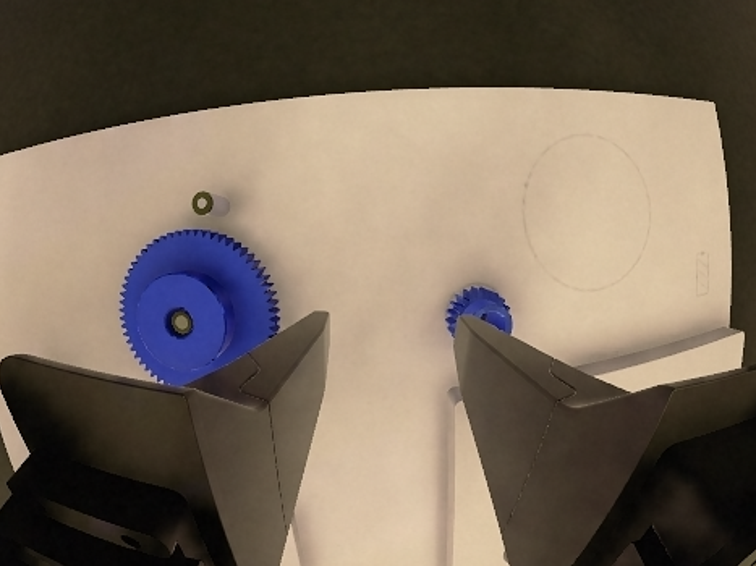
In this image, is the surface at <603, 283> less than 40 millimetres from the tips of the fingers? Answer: no
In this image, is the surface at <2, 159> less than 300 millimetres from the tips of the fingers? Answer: yes
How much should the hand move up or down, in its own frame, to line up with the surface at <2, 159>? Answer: up 51 millimetres
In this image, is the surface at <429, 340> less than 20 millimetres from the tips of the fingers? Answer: no
